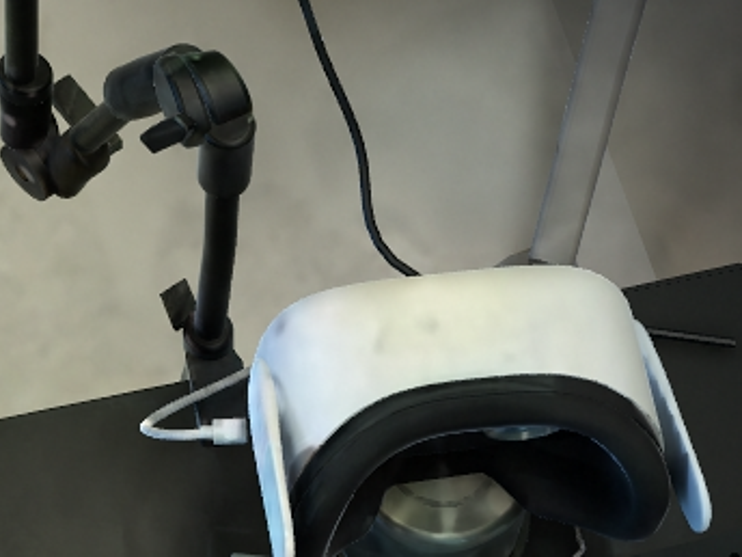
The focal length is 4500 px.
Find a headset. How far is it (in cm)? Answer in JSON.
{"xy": [404, 365], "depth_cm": 188.6}
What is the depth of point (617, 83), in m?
2.855
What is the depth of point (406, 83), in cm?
299.3
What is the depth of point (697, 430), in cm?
206.3
